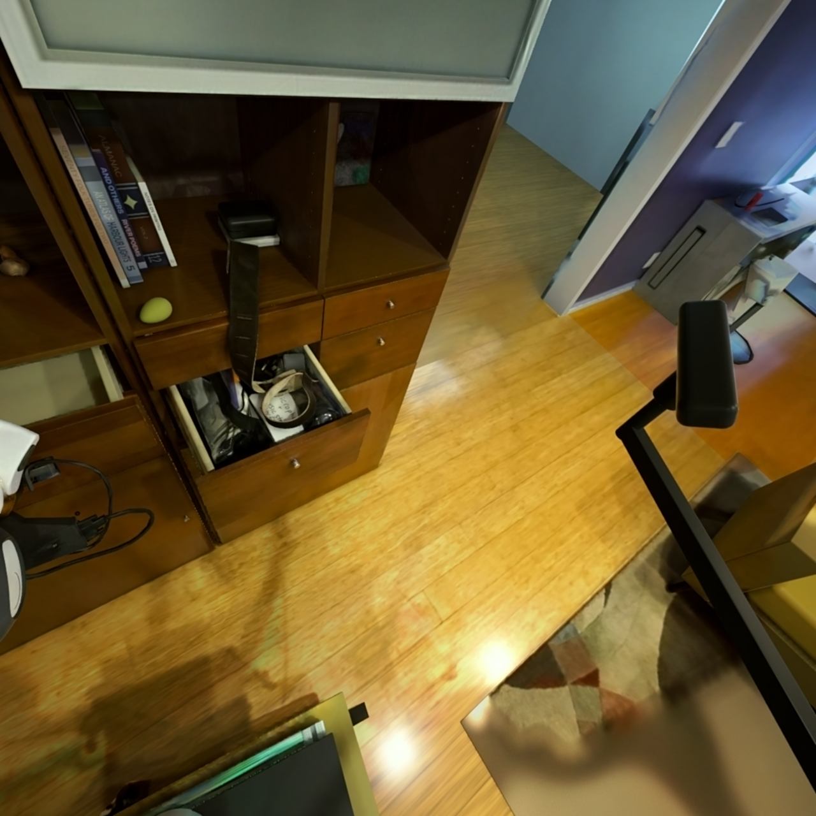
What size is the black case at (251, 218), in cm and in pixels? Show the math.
Real size: about 11.2 cm
Endpoints: (220, 221), (274, 216)
Size in pixels = sqrt((274 - 220)^2 + (221 - 216)^2) = 54 px
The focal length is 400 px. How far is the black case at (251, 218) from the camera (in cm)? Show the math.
Depth = focal length * real size / size in pixels = 400 * 11.2 / 54 = 83.0 cm
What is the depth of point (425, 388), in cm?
219.9
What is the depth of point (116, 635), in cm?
129.3
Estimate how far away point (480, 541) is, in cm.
176.0
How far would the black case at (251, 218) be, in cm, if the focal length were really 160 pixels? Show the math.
Depth = focal length * real size / size in pixels = 160 * 11.2 / 54 = 33.2 cm
